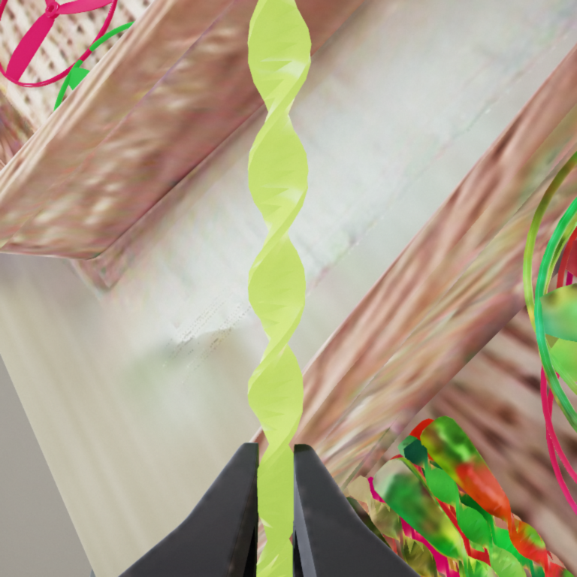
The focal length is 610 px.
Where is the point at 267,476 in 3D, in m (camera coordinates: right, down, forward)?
(-0.004, 0.033, 0.107)

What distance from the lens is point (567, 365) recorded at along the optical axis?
19.2 cm

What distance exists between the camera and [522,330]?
0.916 feet

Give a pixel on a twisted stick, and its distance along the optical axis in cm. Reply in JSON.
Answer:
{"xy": [397, 493], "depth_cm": 24.9}

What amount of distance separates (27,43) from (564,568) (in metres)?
0.489

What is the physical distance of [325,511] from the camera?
3.22 inches

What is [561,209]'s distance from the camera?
0.249 m

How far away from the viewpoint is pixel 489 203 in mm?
202

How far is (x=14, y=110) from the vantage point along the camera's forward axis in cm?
46.7

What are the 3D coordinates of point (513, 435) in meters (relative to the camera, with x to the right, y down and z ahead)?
(0.100, 0.065, 0.272)

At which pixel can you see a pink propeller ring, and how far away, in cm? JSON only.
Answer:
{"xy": [13, 69], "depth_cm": 47.3}

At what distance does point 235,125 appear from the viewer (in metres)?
0.376

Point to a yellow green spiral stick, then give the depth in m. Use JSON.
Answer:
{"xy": [279, 273], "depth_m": 0.101}

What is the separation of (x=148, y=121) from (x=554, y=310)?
0.232m

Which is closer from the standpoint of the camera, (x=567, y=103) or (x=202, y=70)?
(x=567, y=103)

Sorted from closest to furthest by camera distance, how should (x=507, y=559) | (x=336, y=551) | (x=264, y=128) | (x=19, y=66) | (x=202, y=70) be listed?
(x=336, y=551) < (x=264, y=128) < (x=507, y=559) < (x=202, y=70) < (x=19, y=66)

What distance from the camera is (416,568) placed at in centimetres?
24.2

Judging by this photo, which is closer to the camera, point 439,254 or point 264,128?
point 264,128

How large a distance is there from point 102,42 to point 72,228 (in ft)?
0.523

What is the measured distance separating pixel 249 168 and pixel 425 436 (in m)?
0.189

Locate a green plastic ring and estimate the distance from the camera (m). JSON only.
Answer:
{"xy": [560, 309], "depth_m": 0.193}
